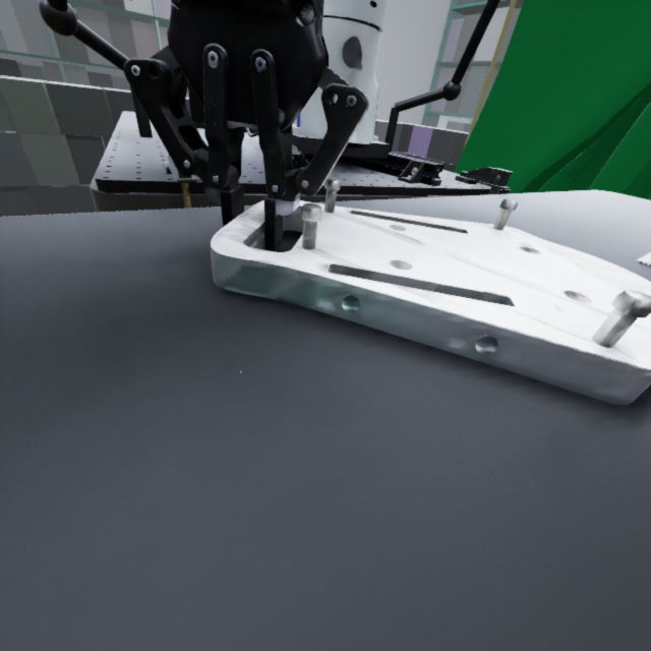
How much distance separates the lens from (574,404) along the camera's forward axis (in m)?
0.135

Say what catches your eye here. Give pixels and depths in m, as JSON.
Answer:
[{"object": "white board", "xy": [526, 304], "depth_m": 0.157}]

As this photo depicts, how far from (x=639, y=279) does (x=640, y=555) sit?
19.5cm

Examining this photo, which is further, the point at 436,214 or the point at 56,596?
the point at 436,214

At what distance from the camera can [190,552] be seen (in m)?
0.077

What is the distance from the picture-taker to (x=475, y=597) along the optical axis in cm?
7.6

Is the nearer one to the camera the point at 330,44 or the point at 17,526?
the point at 17,526

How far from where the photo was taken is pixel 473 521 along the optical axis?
3.56 inches

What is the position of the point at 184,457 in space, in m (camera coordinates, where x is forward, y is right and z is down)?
(0.097, -0.044, 0.041)

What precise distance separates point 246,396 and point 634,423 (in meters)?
0.160

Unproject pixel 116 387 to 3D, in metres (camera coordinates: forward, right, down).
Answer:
(0.116, -0.078, 0.023)

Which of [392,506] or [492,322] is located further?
[492,322]

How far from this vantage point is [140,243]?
21.9 cm

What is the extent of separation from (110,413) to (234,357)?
48 millimetres

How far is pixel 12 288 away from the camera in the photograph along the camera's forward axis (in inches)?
6.27

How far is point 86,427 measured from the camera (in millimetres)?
101

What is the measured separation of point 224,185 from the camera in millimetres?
195

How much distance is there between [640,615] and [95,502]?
0.142 metres
